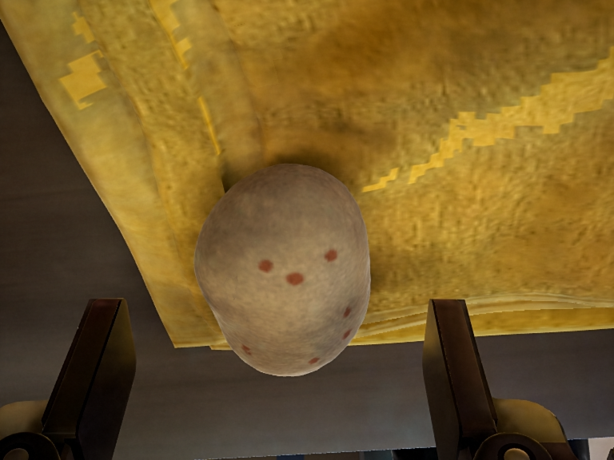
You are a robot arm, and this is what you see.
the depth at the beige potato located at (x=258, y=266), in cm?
15.4 cm
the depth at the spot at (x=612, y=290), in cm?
20.9 cm
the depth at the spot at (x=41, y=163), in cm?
20.0 cm
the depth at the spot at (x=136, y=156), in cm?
17.4 cm
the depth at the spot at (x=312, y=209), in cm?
15.4 cm
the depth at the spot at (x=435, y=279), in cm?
20.9 cm
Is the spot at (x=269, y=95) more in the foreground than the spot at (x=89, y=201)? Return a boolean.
True
